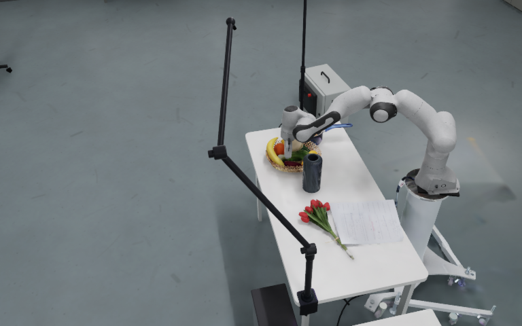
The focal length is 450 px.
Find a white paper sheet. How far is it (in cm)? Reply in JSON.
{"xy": [358, 225], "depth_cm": 214.4}
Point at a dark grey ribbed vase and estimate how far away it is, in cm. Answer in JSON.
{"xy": [312, 170], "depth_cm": 220.6}
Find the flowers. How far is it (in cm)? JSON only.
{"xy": [322, 220], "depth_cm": 211.3}
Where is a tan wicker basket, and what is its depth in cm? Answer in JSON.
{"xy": [281, 168], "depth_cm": 243.1}
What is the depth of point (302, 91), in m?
3.038
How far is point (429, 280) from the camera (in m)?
2.768
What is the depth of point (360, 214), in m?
2.193
